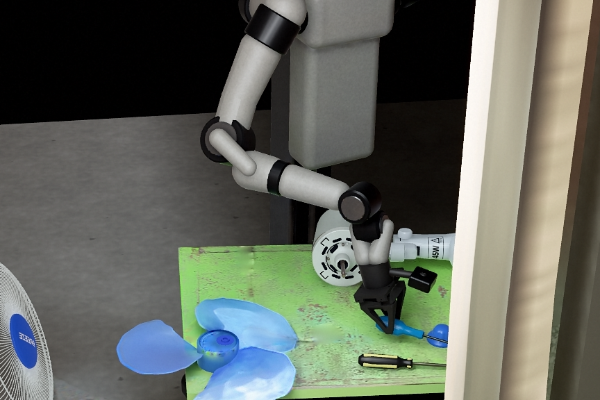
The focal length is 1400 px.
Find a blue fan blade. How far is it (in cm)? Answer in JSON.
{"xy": [246, 371], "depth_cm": 246.8}
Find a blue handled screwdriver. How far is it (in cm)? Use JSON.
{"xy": [407, 330], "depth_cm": 256.3}
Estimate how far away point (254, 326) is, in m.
2.604
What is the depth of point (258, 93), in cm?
256.9
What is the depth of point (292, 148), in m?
2.882
